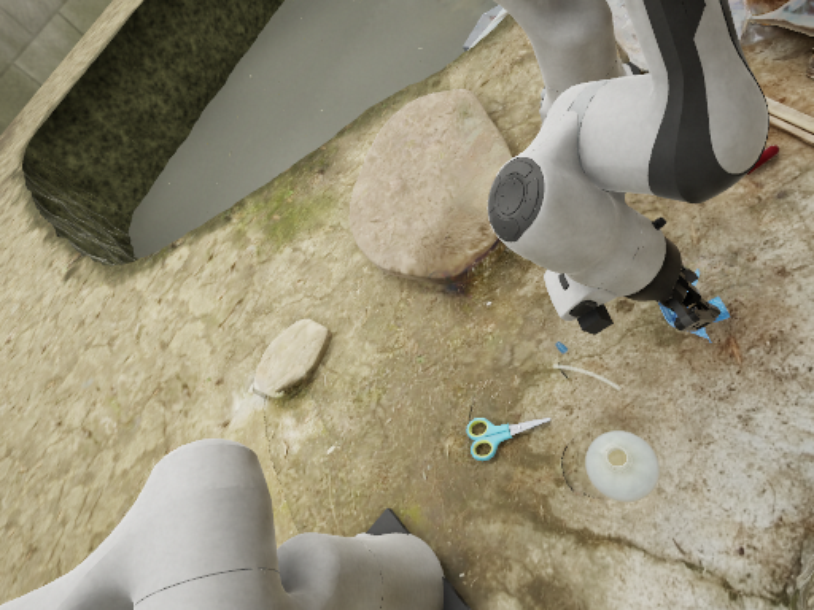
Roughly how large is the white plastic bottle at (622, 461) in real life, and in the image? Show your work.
True size ≈ 7.9 cm
Edge pixels: (622, 430), (622, 501)
Size in the image = 501 - 430 = 71 px
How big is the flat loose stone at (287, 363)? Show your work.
True size ≈ 16.0 cm
Edge pixels: (267, 395), (316, 322)
Size in the image = sqrt((316 - 267)^2 + (395 - 322)^2) = 88 px
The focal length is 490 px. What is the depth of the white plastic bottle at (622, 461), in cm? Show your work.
Distance from the camera = focal length * true size / size in the image = 490 * 7.9 / 71 = 54.5 cm
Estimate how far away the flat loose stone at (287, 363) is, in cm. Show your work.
Distance from the camera = focal length * true size / size in the image = 490 * 16.0 / 88 = 89.1 cm
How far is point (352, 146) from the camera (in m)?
1.182
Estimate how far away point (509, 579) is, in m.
0.612
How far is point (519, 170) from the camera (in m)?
0.411
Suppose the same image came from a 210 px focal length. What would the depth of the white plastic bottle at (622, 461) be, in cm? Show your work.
Distance from the camera = focal length * true size / size in the image = 210 * 7.9 / 71 = 23.4 cm
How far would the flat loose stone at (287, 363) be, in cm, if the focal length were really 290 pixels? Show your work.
Distance from the camera = focal length * true size / size in the image = 290 * 16.0 / 88 = 52.7 cm
